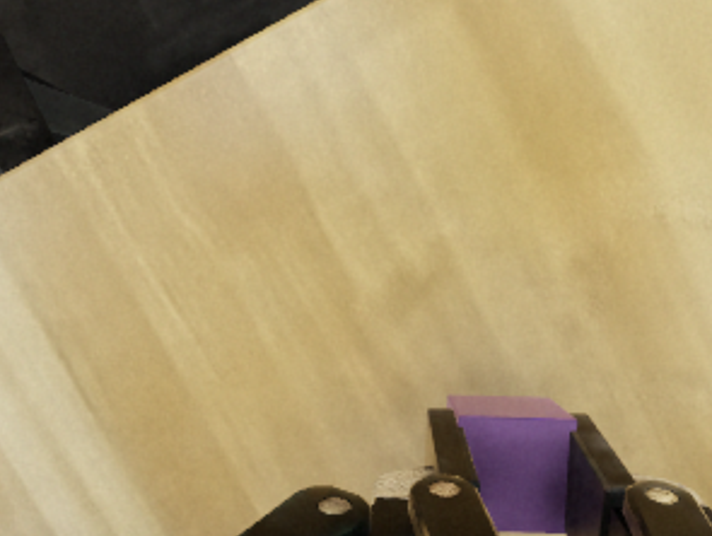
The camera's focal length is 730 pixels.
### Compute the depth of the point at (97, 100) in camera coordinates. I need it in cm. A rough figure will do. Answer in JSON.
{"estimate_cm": 94}

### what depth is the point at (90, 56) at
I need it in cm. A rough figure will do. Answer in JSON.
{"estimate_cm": 94}

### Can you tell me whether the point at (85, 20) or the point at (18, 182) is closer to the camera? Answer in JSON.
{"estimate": "point at (18, 182)"}

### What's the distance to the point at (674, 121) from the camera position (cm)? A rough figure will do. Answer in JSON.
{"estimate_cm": 19}

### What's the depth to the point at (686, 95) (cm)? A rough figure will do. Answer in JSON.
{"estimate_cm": 19}

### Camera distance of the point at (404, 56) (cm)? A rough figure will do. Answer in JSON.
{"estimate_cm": 19}

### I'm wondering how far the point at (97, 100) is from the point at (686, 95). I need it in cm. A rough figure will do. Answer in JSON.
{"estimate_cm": 86}

